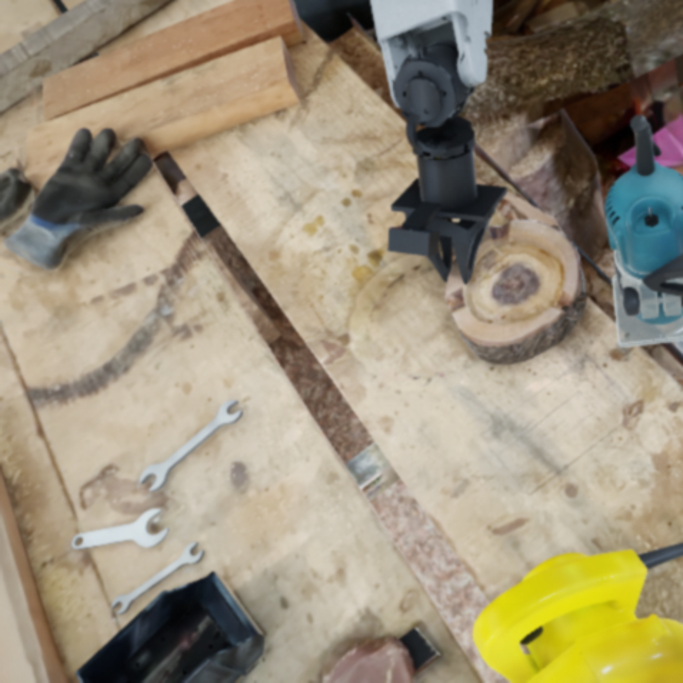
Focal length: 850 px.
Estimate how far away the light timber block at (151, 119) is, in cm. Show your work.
Actual size ~ 41.4 cm
Opposite edges: (24, 166), (294, 67)
Apparent size = sqrt((294 - 24)**2 + (166 - 67)**2) = 288 px
Distance from the camera = focal length * actual size / apparent size = 850 * 41.4 / 288 = 122.2 cm
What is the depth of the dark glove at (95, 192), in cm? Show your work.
Actual size ~ 21.3 cm
Opposite edges: (44, 269), (129, 141)
Apparent size = sqrt((129 - 44)**2 + (269 - 141)**2) = 154 px
Distance from the camera = focal length * actual size / apparent size = 850 * 21.3 / 154 = 117.6 cm
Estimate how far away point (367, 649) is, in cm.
80.0
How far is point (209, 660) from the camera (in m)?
0.766
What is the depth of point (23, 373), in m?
1.092
